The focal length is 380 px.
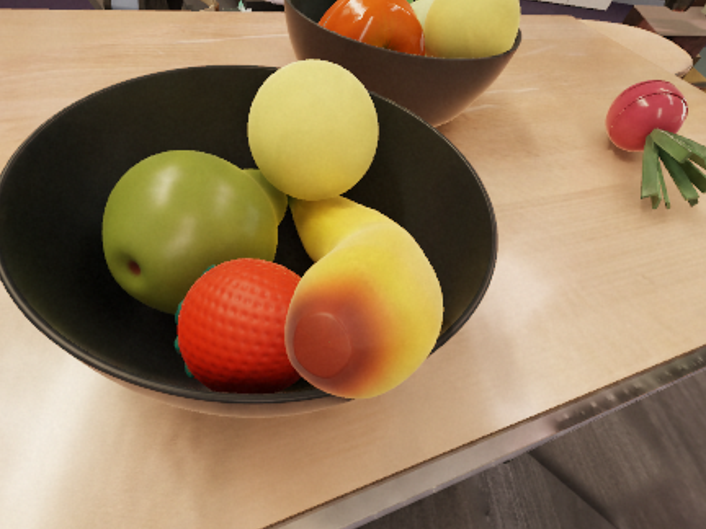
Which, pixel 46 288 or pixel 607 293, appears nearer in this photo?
pixel 46 288

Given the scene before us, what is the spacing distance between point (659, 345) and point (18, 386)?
0.971 ft

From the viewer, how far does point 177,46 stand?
0.33 m

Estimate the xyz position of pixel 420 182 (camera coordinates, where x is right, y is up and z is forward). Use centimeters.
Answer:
(3.0, 3.8, 18.9)

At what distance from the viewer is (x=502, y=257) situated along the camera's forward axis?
231mm

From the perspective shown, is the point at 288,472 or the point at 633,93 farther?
the point at 633,93

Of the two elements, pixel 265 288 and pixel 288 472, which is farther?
pixel 288 472

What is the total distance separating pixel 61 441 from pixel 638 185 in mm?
390

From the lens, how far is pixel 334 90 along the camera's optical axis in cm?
15.3

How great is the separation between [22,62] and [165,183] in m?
0.27

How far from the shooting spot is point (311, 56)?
25.6cm

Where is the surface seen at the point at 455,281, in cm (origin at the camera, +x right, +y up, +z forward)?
(3.7, -0.8, 14.9)

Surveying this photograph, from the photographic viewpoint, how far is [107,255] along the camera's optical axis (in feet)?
0.41

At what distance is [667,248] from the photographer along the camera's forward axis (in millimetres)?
267

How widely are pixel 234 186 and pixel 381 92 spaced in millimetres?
155

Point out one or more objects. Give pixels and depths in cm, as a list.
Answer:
- pale yellow ball [308,121]: 15.0 cm
- red radish [654,123]: 31.1 cm
- yellow banana [388,306]: 5.3 cm

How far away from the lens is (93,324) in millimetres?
122

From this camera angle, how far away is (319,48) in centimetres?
24.6
